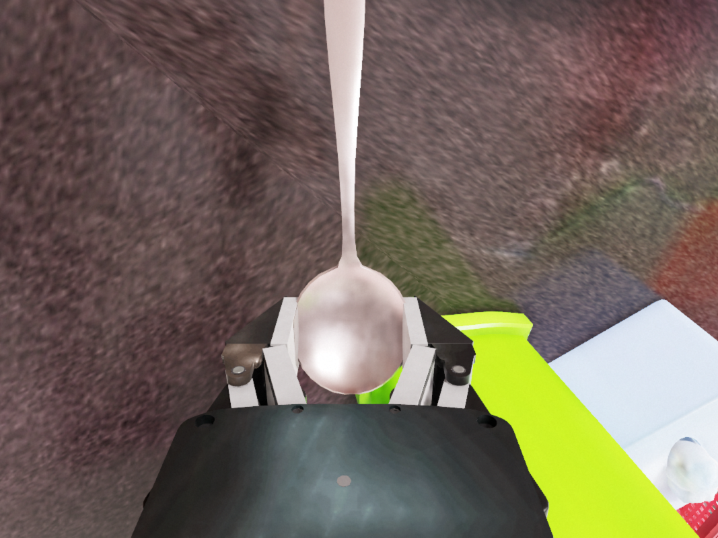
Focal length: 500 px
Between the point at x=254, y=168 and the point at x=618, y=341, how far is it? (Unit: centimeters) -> 31.7
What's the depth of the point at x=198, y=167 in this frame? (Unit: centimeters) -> 26.0
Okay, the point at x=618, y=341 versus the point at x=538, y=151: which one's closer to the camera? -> point at x=538, y=151
